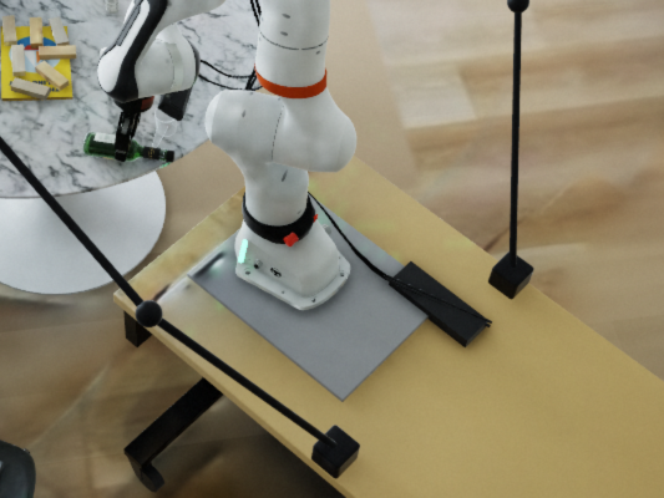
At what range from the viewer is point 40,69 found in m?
2.70

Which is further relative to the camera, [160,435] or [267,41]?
[160,435]

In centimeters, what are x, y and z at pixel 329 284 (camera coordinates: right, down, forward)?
(-0.5, 6.5, 244.7)

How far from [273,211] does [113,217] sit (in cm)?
118.1

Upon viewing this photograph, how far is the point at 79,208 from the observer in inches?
132.56

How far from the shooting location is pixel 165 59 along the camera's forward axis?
232.0 centimetres

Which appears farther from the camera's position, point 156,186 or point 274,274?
point 156,186

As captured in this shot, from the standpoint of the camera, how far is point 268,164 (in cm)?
226.0

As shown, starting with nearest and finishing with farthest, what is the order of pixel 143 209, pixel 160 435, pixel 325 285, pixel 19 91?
pixel 325 285
pixel 19 91
pixel 160 435
pixel 143 209

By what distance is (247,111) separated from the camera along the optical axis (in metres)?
2.18

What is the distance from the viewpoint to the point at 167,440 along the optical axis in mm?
2932

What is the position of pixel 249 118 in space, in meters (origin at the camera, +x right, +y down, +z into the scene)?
(-0.135, -0.213, 2.177)

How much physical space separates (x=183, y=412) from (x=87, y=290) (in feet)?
1.66

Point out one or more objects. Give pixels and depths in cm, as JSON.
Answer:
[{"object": "yellow rectangular slab", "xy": [55, 64], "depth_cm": 272.9}, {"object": "green sauce bottle", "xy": [94, 147], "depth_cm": 257.6}]

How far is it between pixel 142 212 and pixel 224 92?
1281 millimetres

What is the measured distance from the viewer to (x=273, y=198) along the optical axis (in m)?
2.29

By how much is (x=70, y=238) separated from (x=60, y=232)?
0.096 feet

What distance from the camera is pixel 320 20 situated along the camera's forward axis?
2.05 m
